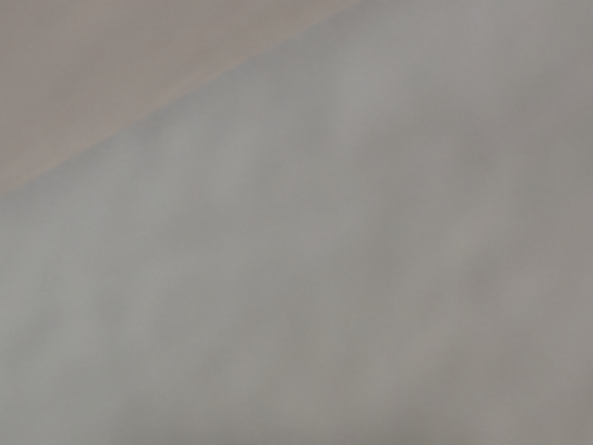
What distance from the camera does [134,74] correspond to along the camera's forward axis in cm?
6.9

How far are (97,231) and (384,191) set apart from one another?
0.061ft

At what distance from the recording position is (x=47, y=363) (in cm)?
9.7

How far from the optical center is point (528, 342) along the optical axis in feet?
0.309

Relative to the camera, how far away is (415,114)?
0.098 metres

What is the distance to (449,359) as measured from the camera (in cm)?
9.4

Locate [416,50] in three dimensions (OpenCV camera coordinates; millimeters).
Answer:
(8, -11, 99)

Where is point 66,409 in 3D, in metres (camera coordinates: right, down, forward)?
(-0.015, 0.012, 0.096)

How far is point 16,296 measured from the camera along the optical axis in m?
0.098

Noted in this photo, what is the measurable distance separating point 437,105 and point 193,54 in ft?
0.101

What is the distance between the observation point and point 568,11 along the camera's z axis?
0.099 meters

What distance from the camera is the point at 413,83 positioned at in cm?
9.9

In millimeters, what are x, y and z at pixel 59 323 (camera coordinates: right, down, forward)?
(-15, 7, 97)

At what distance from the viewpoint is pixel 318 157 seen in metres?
0.098
